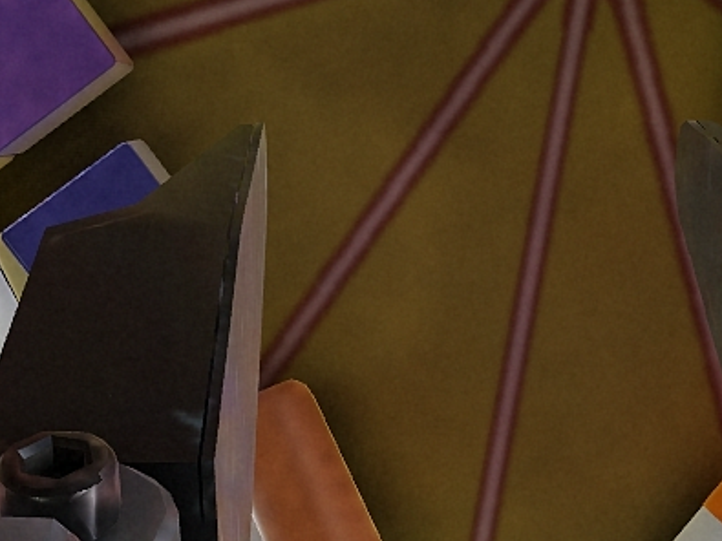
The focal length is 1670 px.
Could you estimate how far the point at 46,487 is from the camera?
69 mm

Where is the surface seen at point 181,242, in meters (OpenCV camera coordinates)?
(-0.011, -0.002, 0.099)

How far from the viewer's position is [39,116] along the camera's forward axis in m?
0.20

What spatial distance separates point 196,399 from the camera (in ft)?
0.27

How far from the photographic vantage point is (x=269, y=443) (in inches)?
8.42

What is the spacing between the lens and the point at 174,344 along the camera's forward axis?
88 millimetres

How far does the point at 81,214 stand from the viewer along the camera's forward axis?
0.674 ft

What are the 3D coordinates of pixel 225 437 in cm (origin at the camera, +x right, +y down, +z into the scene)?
(-0.7, 0.9, 8.6)

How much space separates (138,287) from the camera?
9.4cm

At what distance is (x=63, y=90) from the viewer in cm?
20.4

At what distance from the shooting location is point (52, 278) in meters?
0.10
